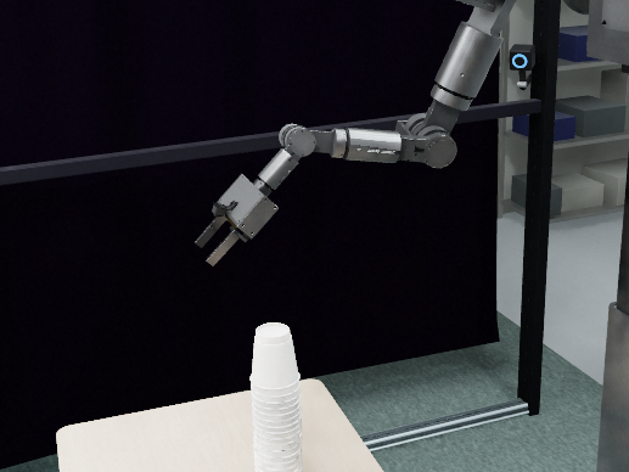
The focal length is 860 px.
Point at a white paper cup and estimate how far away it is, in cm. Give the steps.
Pixel: (265, 371)
Opposite edges: (274, 322), (274, 390)
Apparent span = 390 - 322 = 68 px
Real span ~ 11.8 cm
Distance from the camera = focal length * real span / apparent span = 860 * 11.8 / 68 = 149.2 cm
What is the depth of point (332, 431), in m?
1.75
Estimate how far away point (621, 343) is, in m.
1.52
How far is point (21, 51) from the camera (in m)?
2.43
